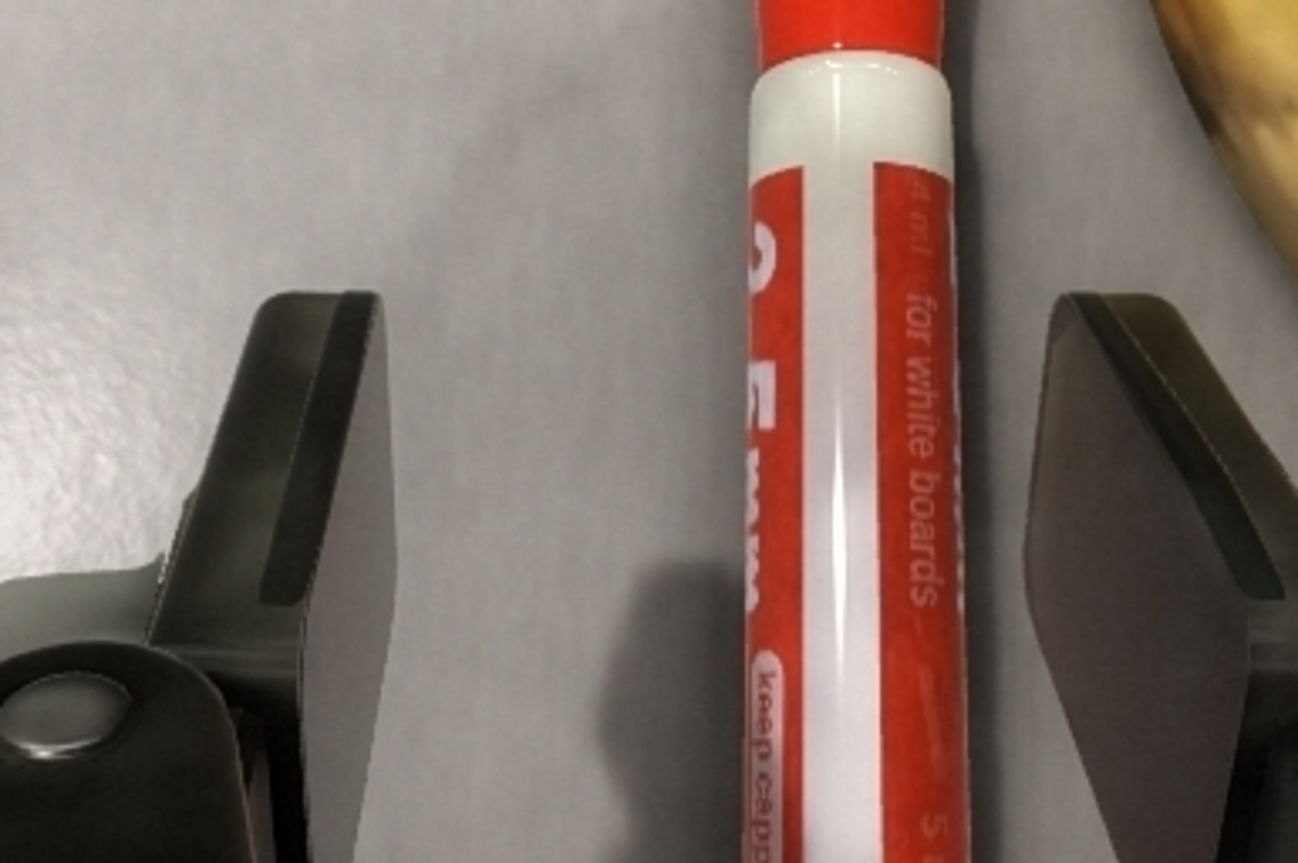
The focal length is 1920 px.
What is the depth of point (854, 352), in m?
0.153
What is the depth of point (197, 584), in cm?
8.3
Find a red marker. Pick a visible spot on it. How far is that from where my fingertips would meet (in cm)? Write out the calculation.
Where the fingertips would meet: pixel (711, 424), depth ≈ 11.8 cm
Red marker: pixel (885, 352), depth ≈ 15.3 cm
Ahead = object depth - fingertip depth = 15.3 - 11.8 = 3.5 cm
Right of the fingertips ≈ 1.6 cm
Down from the fingertips ≈ -0.4 cm
Total distance = √(ahead² + right² + down²) = √(3.5² + 1.6² + (-0.4)²) = 3.9 cm
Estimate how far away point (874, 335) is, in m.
0.153
